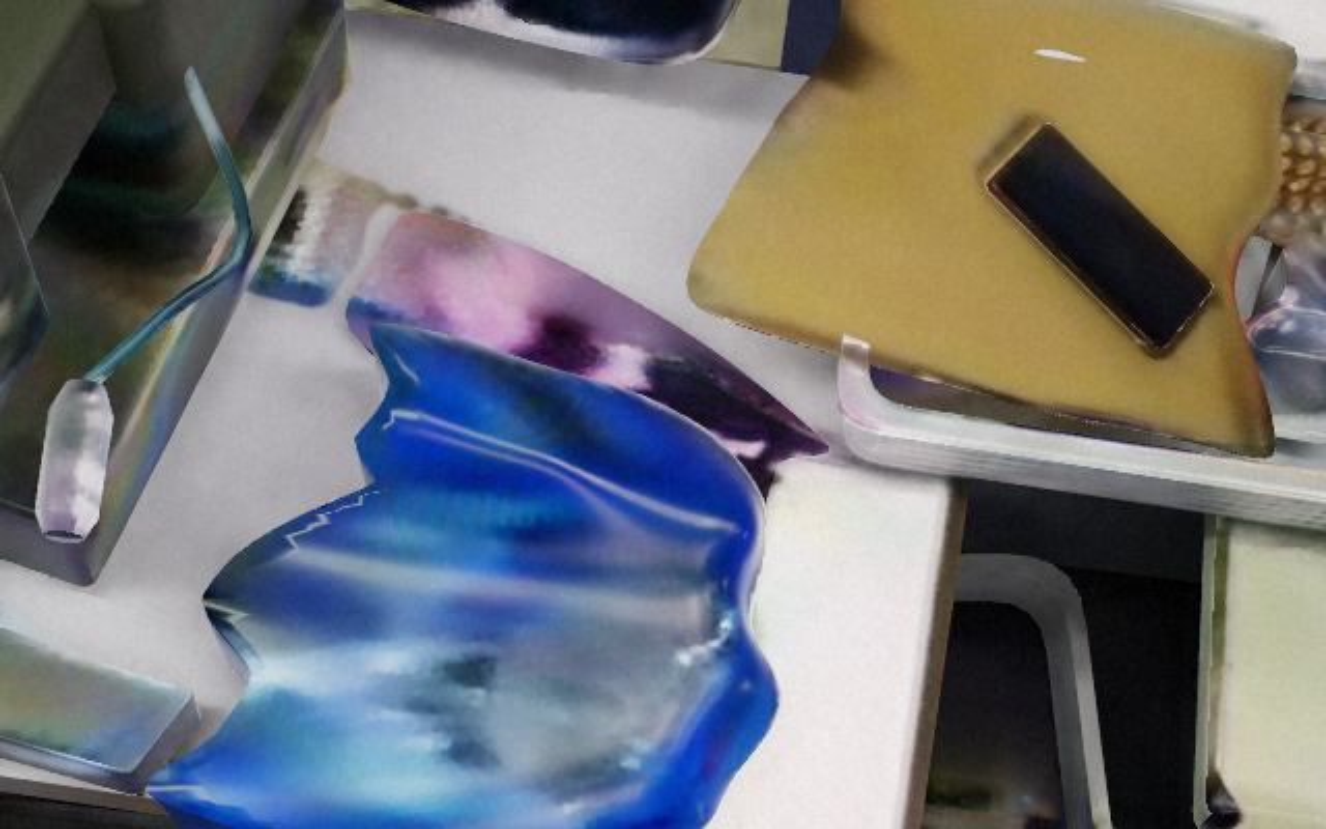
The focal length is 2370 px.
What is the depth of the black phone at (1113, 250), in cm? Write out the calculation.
Real span: about 16.6 cm
Edge pixels: (1015, 151), (1186, 323)
Span in the image = sqrt((1186 - 1015)^2 + (323 - 151)^2) = 243 px
Distance = focal length * real span / span in the image = 2370 * 16.6 / 243 = 161.9 cm
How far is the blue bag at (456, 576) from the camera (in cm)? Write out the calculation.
Real span: about 35.4 cm
Edge pixels: (215, 576), (761, 576)
Span in the image = 761 - 215 = 546 px
Distance = focal length * real span / span in the image = 2370 * 35.4 / 546 = 153.7 cm
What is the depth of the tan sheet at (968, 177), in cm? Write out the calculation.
Real span: about 35.1 cm
Edge pixels: (768, 131), (1247, 241)
Span in the image = sqrt((1247 - 768)^2 + (241 - 131)^2) = 491 px
Distance = focal length * real span / span in the image = 2370 * 35.1 / 491 = 169.4 cm
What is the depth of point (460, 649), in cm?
151.1
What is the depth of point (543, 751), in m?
1.49
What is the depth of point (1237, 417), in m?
1.60
